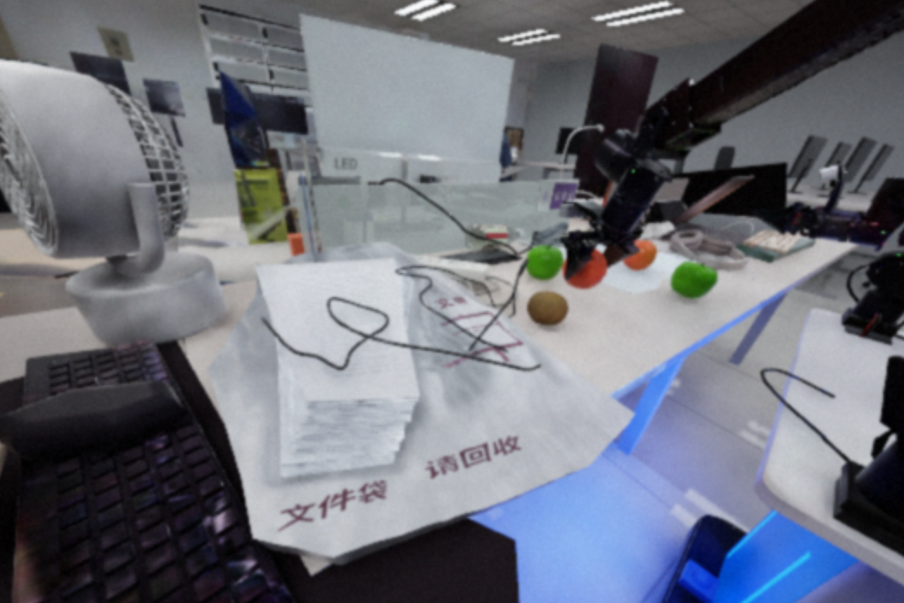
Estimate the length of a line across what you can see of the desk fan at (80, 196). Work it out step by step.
Actual size ~ 19.9 cm
Edges: (22, 226), (177, 148)
Size in pixels = sqrt((177 - 22)**2 + (226 - 148)**2) = 174 px
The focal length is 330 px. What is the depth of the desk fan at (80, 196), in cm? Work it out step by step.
Distance from the camera = focal length * actual size / size in pixels = 330 * 19.9 / 174 = 37.7 cm
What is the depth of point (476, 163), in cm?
96.3
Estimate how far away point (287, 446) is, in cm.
28.2
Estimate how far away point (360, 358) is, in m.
0.332
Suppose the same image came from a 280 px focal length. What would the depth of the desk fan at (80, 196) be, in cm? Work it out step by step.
Distance from the camera = focal length * actual size / size in pixels = 280 * 19.9 / 174 = 32.0 cm
